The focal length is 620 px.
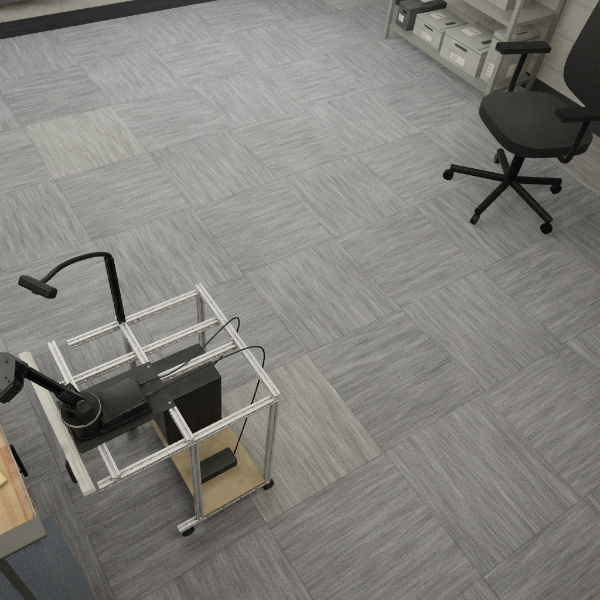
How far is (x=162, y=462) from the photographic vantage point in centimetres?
213.0

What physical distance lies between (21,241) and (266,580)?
1.829 m

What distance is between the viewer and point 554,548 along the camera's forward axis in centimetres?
205.0

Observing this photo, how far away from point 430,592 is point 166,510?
2.891 ft

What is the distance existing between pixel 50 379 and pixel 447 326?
5.816ft

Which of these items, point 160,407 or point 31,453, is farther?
point 31,453

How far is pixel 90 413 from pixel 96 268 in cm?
139.0

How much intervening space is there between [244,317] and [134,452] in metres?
0.723

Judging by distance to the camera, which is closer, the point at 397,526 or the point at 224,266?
the point at 397,526

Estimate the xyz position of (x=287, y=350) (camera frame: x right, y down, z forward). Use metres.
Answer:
(-0.049, 0.203, 2.496)

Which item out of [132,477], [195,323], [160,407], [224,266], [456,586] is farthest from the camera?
[224,266]

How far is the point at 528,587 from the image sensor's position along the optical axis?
195.8 cm

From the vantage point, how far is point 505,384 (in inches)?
97.55

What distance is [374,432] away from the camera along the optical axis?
7.484 feet

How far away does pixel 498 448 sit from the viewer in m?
2.282

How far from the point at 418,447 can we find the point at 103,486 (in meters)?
1.203

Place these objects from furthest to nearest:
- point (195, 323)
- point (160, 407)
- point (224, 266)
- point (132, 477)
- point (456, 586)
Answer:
point (224, 266)
point (195, 323)
point (132, 477)
point (456, 586)
point (160, 407)

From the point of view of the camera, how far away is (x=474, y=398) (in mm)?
2421

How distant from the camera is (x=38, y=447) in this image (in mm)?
2124

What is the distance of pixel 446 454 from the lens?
224.7cm

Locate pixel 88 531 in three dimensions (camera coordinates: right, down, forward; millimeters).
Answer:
(-670, 735, 1953)

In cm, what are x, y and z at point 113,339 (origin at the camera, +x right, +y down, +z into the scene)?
(-74.4, 15.8, 245.4)

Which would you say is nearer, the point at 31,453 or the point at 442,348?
the point at 31,453
